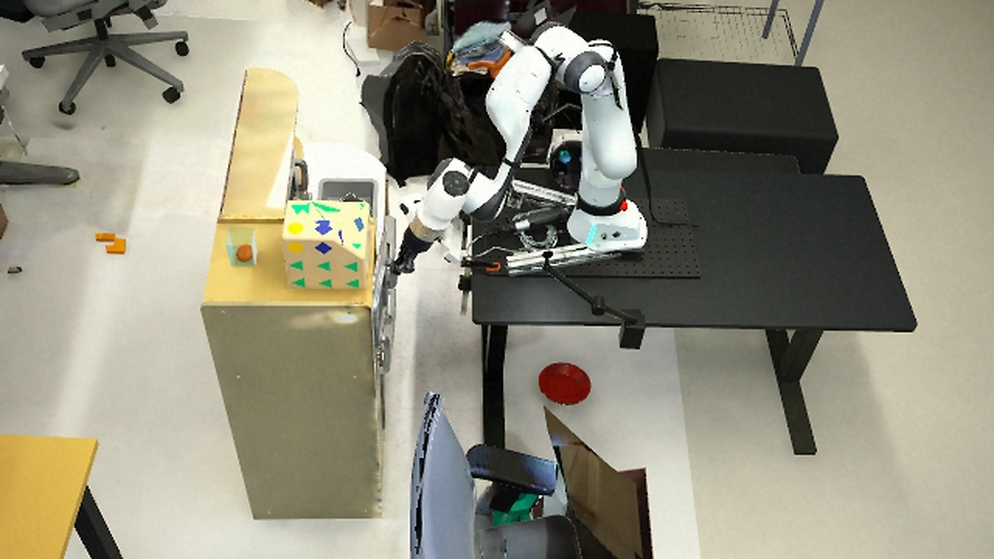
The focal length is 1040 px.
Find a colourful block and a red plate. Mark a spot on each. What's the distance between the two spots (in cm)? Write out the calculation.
Colourful block: pixel (325, 253), depth ≈ 230.4 cm
Red plate: pixel (555, 379), depth ≈ 347.9 cm
Difference across the image ≈ 69.9 cm
Depth difference = 347.9 - 230.4 = 117.5 cm
Distance = sqrt(difference across the image^2 + depth difference^2) = sqrt(69.9^2 + 117.5^2) = 136.7 cm
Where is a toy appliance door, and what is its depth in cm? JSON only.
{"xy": [381, 309], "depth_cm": 260.9}
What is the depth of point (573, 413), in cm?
342.3
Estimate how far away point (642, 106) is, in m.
4.231
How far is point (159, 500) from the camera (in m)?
3.132
